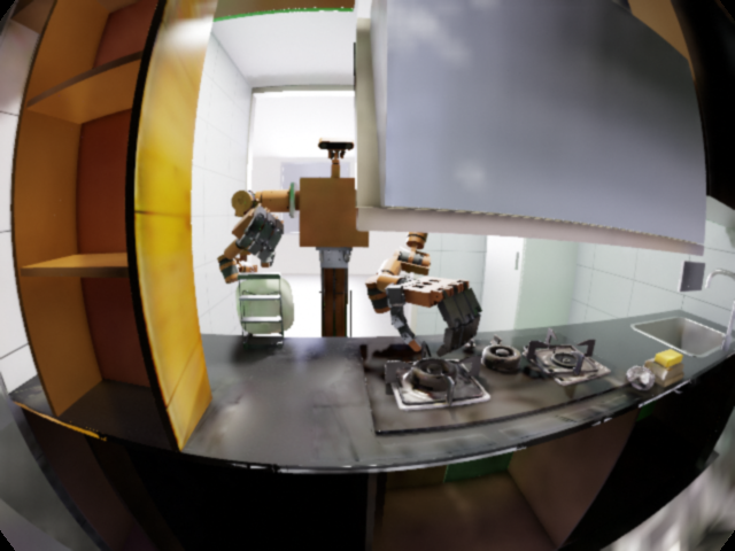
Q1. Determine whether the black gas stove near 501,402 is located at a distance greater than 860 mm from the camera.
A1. nope

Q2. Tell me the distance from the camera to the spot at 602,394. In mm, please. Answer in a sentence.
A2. In camera coordinates, the spot at 602,394 has a depth of 561 mm.

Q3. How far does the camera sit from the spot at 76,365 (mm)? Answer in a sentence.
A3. From where the picture was taken, the spot at 76,365 is about 458 mm away.

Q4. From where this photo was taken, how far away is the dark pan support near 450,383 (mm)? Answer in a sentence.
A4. The dark pan support near 450,383 sits 563 mm from the camera.

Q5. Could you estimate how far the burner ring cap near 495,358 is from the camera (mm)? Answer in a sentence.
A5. The burner ring cap near 495,358 has a depth from the camera of 718 mm.

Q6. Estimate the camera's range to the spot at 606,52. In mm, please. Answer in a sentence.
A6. In this image, the depth of the spot at 606,52 is roughly 334 mm.

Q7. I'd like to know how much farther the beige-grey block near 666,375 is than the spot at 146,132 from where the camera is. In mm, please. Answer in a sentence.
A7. Relative to the camera, the beige-grey block near 666,375 is deeper than the spot at 146,132 by 187 mm.

